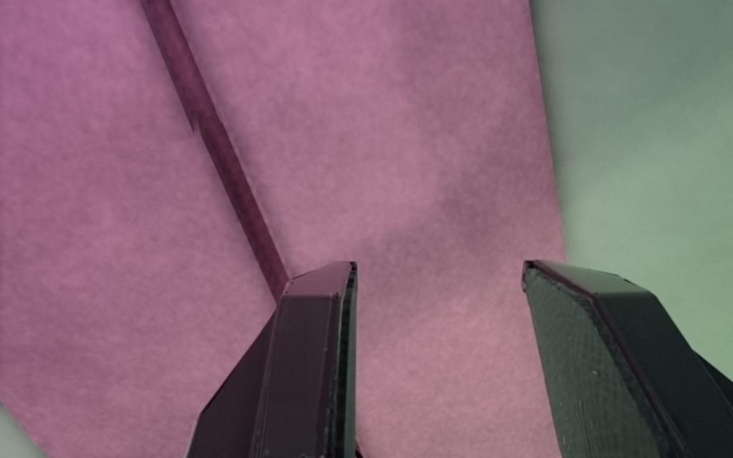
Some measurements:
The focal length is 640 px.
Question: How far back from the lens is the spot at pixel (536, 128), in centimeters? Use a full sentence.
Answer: Along the camera's viewing axis, the spot at pixel (536, 128) is 18.4 cm out.

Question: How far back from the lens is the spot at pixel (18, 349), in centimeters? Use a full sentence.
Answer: Along the camera's viewing axis, the spot at pixel (18, 349) is 17.7 cm out.

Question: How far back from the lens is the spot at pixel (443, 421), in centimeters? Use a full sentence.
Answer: Along the camera's viewing axis, the spot at pixel (443, 421) is 22.7 cm out.

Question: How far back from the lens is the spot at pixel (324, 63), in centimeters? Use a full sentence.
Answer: Along the camera's viewing axis, the spot at pixel (324, 63) is 16.0 cm out.

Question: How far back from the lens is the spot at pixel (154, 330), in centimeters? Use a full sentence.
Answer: Along the camera's viewing axis, the spot at pixel (154, 330) is 18.4 cm out.

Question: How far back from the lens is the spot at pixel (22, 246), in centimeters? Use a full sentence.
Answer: Along the camera's viewing axis, the spot at pixel (22, 246) is 16.4 cm out.

